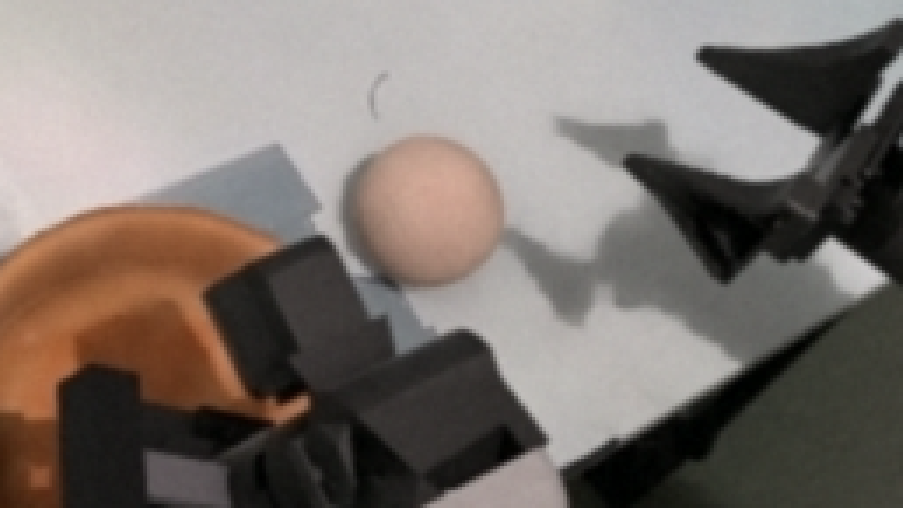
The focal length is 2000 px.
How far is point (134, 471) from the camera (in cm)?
83.4
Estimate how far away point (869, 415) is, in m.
2.208
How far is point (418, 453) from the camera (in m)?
0.768
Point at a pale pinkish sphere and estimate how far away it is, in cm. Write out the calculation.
Pixel: (439, 211)
Opposite edges: (353, 211), (504, 211)
Span in pixels = 504 − 353 = 151 px
Actual span ≈ 8.6 cm
Distance = focal length × actual span / span in pixels = 2000 × 8.6 / 151 = 113.9 cm
